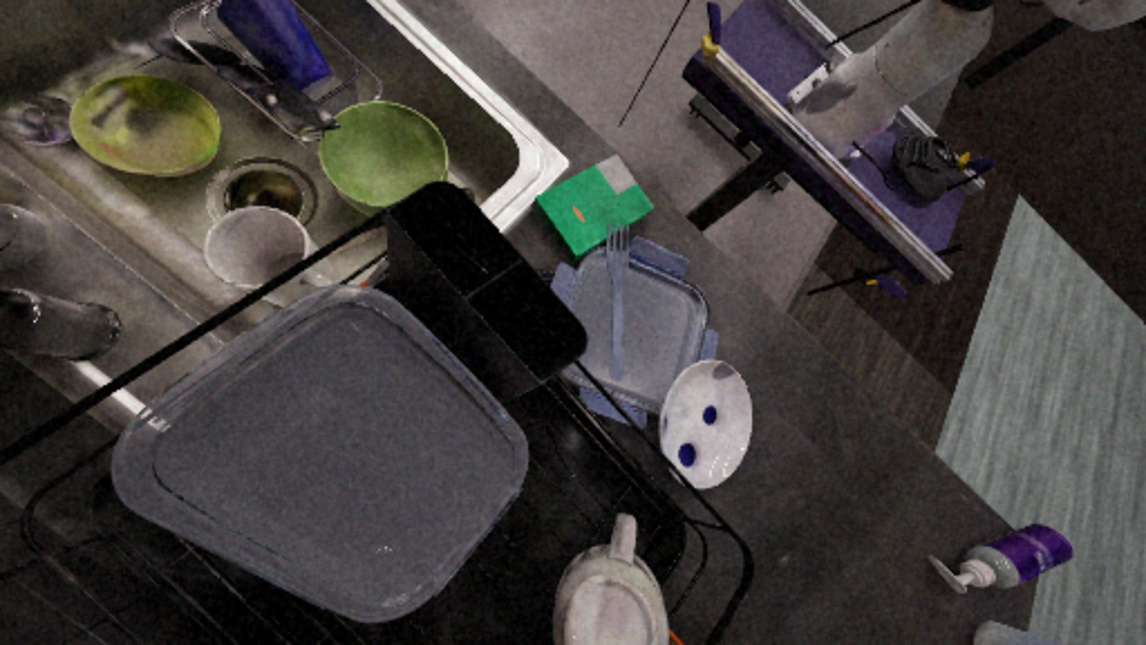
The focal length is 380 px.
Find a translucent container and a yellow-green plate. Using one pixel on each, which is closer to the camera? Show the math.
Translucent container: pixel (314, 496), depth ≈ 22.7 cm
Yellow-green plate: pixel (139, 104), depth ≈ 44.9 cm
Depths: 22.7 < 44.9
Closer: translucent container
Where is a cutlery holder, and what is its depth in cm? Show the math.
Position in the image: (437, 303)
Opposite edges: (396, 202), (552, 378)
Span in the image = sqrt((552 - 396)^2 + (378 - 202)^2) = 235 px
Real span ≈ 16.6 cm
Depth = focal length * real span / span in the image = 380 * 16.6 / 235 = 26.8 cm
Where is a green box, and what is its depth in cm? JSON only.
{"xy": [574, 200], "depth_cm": 43.4}
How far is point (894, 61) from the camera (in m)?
0.567
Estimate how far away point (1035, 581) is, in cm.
53.9
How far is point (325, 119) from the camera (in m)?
0.433
